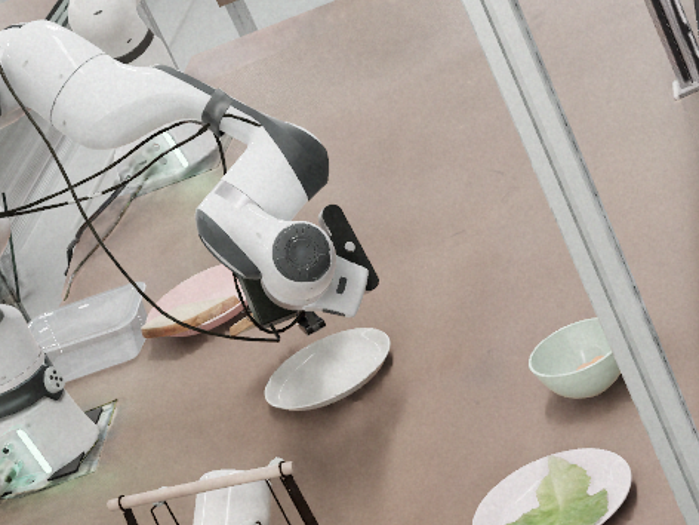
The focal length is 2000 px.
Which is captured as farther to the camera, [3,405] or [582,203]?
[3,405]

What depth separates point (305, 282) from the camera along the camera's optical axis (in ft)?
7.64

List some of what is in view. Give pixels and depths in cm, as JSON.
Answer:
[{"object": "lettuce leaf", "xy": [563, 506], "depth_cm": 218.6}, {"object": "clear plastic box", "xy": [122, 349], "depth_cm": 304.5}, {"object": "white plate", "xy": [341, 370], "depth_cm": 271.8}, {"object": "clear plastic container", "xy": [85, 322], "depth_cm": 309.1}, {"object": "green bowl", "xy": [553, 350], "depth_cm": 242.3}]

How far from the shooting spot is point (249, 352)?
9.533 feet

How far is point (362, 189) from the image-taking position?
327.9 centimetres

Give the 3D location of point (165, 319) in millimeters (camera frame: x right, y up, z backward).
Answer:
(-279, -86, -3030)

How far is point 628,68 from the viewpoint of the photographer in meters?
3.24

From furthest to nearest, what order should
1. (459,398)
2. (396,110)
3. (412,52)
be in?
(412,52)
(396,110)
(459,398)

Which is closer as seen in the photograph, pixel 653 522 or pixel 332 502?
pixel 653 522

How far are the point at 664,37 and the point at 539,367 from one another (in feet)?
2.67

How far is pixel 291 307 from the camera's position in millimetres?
2467

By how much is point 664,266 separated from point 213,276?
0.85 m

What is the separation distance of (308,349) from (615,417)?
599 millimetres

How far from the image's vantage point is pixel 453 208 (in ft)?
10.00

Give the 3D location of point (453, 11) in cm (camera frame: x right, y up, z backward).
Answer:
(20.3, 48.7, -389.4)

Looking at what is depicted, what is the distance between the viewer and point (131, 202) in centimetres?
371.3

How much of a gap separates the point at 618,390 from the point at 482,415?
0.595 ft

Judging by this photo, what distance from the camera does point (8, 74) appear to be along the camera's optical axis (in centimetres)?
245.4
